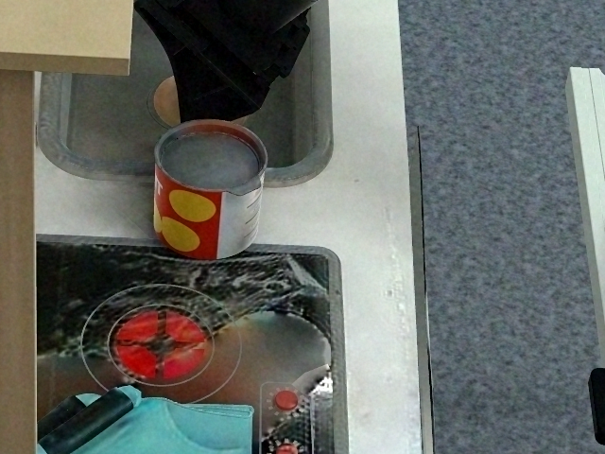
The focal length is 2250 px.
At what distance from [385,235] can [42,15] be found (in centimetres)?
55.9

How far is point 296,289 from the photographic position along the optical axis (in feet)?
4.30

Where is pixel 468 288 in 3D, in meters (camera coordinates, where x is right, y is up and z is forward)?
(0.162, -0.060, 2.196)

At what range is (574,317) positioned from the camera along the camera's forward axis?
7.156 feet

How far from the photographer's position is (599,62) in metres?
2.44

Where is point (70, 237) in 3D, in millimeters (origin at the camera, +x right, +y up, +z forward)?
(-137, -6, 1325)

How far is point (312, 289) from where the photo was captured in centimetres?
131.3

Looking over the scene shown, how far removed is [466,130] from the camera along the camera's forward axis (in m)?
2.35

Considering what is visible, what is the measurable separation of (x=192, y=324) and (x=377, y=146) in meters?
0.19

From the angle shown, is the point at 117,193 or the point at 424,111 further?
the point at 424,111

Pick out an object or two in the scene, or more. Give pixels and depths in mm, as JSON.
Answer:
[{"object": "can", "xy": [177, 208], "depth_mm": 1299}]

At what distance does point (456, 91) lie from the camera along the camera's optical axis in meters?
2.39

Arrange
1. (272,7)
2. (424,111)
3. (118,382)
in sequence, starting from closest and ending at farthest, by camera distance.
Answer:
1. (118,382)
2. (272,7)
3. (424,111)

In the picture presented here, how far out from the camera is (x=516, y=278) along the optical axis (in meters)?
2.21

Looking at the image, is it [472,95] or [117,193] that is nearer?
[117,193]

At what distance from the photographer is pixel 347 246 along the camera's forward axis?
1.34 metres

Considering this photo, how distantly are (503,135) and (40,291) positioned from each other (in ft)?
3.68

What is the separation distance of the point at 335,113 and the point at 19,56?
0.63m
